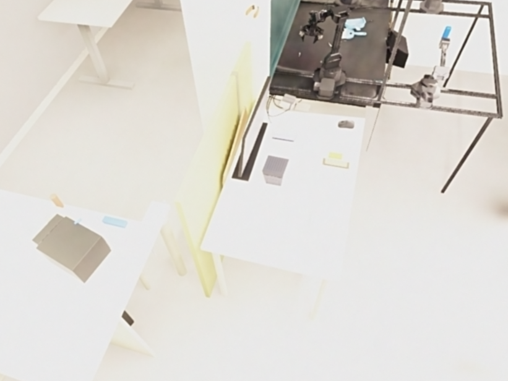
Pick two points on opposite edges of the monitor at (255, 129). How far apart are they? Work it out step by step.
True size ≈ 52.7 cm
Edges: (238, 179), (269, 89)
Apparent size = √((269 − 238)² + (179 − 89)²) = 95 px
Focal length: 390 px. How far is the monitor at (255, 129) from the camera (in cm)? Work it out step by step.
Depth = focal length × true size / apparent size = 390 × 52.7 / 95 = 216.3 cm
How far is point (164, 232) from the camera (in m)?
2.150
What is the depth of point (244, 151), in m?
1.945
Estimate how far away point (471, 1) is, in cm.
282.4
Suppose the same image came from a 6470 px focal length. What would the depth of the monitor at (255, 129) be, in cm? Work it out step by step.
Depth = focal length × true size / apparent size = 6470 × 52.7 / 95 = 3589.1 cm
